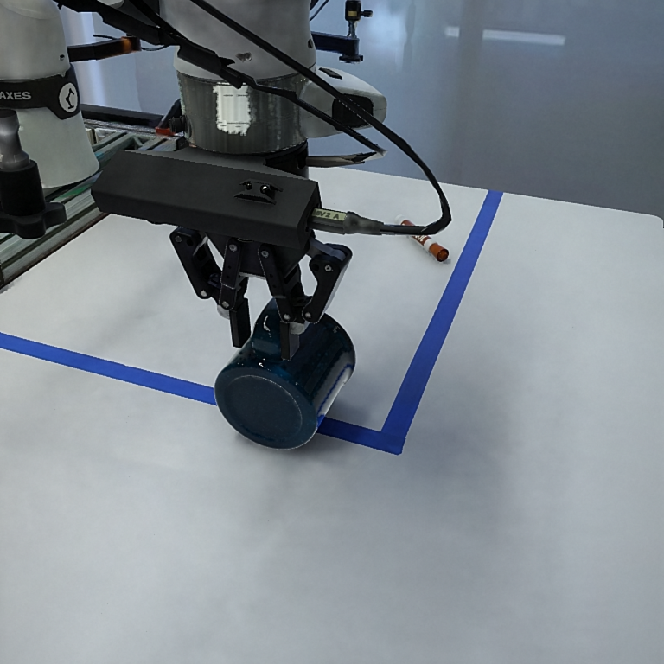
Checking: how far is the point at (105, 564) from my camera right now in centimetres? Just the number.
53.1
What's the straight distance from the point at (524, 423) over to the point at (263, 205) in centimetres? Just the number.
38.7
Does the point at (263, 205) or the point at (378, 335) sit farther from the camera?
point at (378, 335)
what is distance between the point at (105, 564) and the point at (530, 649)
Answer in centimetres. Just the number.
30.9
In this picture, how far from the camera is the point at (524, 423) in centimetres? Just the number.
67.3
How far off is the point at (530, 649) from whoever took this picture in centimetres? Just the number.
48.2
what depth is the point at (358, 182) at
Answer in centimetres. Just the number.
114.6
